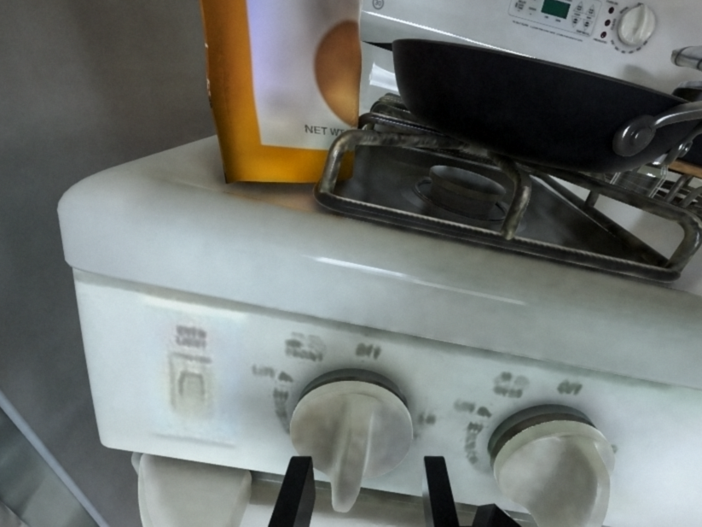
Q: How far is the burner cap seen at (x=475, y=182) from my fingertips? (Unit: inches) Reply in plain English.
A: 7.8 inches from the fingertips.
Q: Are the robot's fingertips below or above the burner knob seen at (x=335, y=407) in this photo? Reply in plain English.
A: The robot's fingertips appear below the burner knob seen at (x=335, y=407) in the photo.
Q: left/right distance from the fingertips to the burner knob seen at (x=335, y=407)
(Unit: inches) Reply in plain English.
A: It's 0.5 inches left.
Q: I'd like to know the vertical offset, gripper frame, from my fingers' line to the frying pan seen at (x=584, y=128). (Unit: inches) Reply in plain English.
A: Jog 4.8 inches up.
